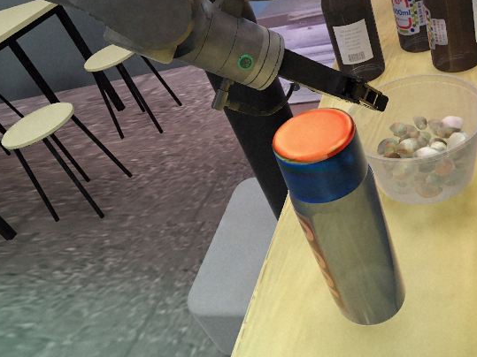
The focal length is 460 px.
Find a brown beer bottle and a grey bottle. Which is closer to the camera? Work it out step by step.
Brown beer bottle: at (447, 9), depth ≈ 63.3 cm
Grey bottle: at (367, 292), depth ≈ 37.8 cm
Compare the depths: 37.8 < 63.3
Closer: grey bottle
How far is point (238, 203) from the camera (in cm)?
134.9
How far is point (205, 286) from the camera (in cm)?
113.3
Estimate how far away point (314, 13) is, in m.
1.880
